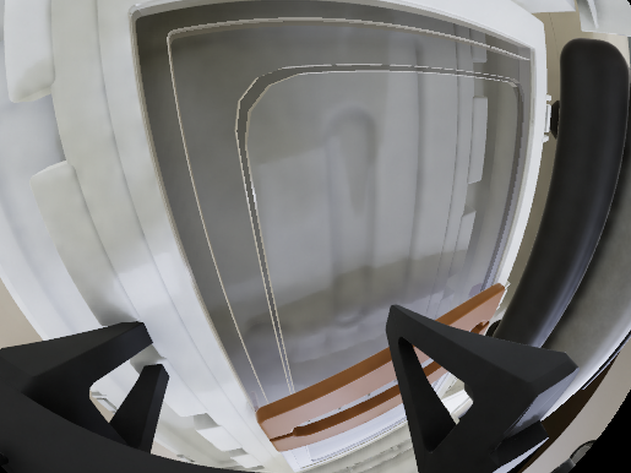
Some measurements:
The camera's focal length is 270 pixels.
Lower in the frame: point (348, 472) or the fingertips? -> point (348, 472)
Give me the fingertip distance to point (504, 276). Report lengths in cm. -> 19.3
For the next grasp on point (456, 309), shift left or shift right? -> right
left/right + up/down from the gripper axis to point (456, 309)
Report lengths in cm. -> right 10.9, down 2.8
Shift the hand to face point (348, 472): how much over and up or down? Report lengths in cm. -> right 8.4, down 33.9
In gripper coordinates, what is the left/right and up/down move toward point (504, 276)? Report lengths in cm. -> right 18.1, down 3.0
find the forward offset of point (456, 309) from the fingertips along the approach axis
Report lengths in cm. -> 2.9
